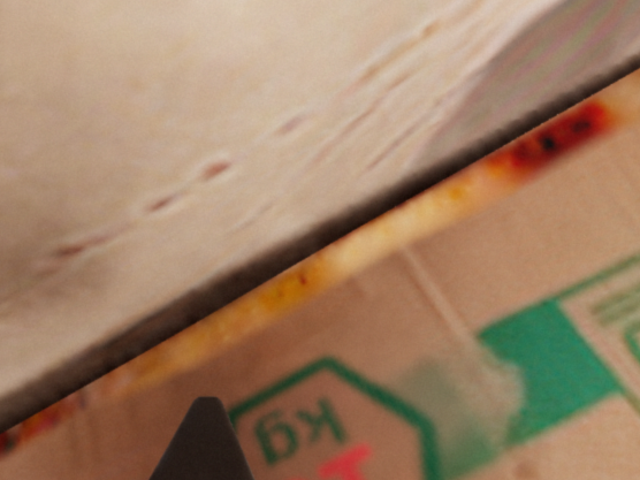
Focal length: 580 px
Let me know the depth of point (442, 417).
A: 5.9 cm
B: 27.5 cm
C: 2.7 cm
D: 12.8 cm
D
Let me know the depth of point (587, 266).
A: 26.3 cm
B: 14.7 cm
B
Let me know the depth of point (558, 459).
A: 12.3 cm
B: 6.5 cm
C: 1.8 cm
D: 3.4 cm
A
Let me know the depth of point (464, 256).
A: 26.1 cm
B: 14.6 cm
B
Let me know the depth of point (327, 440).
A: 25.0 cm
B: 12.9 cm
B
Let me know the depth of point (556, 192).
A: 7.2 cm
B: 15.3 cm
B
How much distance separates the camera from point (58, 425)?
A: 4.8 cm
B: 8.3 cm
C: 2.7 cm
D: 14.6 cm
D
